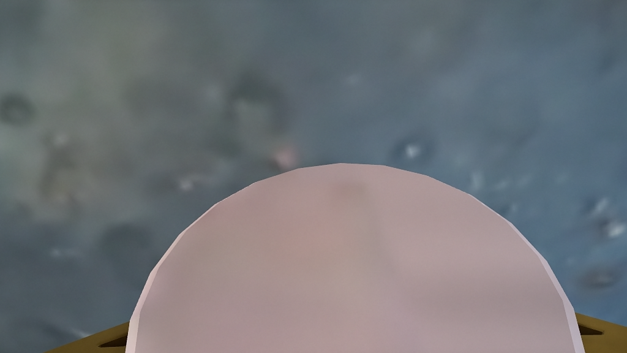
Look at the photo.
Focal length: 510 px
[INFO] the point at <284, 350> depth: 6.4 cm
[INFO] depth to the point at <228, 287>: 7.1 cm
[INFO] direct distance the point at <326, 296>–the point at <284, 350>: 0.9 cm
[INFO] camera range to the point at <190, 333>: 6.6 cm
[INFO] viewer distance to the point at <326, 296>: 6.9 cm
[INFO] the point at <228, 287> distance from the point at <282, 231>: 1.2 cm
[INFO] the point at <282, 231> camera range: 7.7 cm
